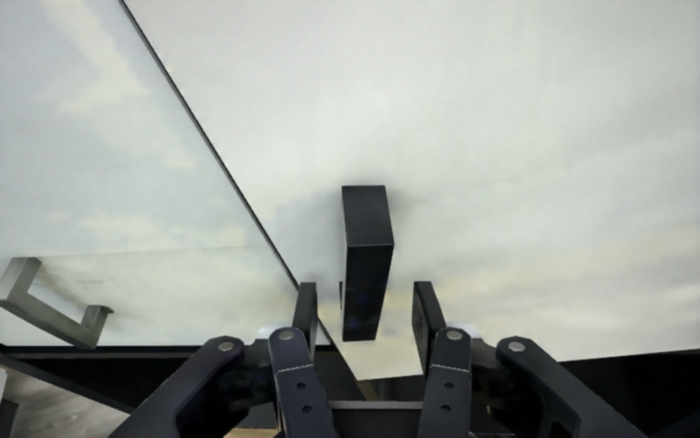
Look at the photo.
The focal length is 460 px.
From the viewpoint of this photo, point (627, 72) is 13.5 centimetres away.
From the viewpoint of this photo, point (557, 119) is 14.9 centimetres away.
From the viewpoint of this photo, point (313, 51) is 12.5 centimetres away.
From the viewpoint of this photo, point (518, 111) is 14.6 centimetres away.
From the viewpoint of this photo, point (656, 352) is 35.5 centimetres away.
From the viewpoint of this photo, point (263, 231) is 24.4 centimetres away.
